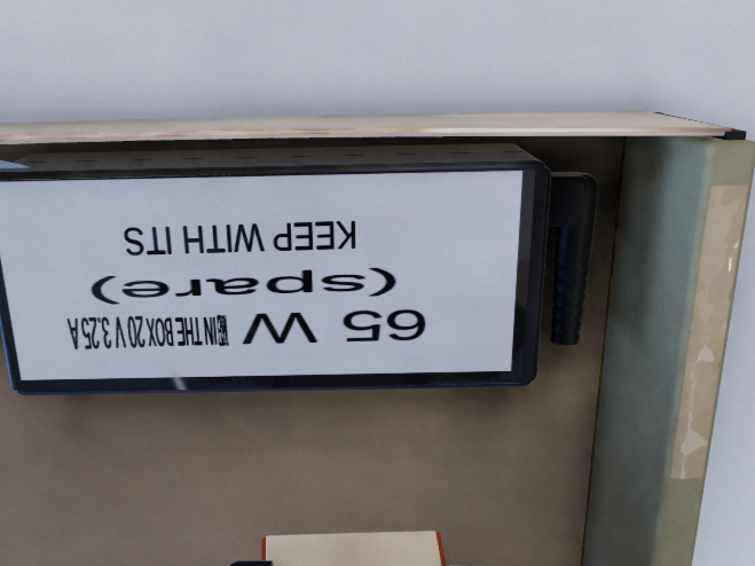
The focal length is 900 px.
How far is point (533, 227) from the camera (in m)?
0.169
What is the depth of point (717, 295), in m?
0.160
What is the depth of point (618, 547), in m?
0.203
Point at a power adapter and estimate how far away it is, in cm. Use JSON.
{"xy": [398, 256], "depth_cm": 17.1}
